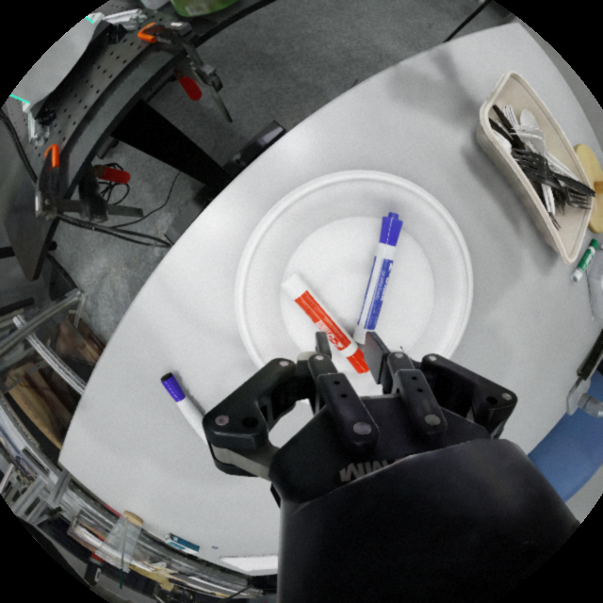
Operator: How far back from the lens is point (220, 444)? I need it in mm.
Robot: 73
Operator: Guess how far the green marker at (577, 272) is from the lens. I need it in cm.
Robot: 20.7
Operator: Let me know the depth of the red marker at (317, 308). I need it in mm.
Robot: 211
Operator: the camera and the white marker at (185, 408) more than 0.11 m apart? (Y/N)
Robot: Y
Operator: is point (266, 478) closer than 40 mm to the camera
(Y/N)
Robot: N
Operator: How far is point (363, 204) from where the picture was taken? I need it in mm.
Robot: 197
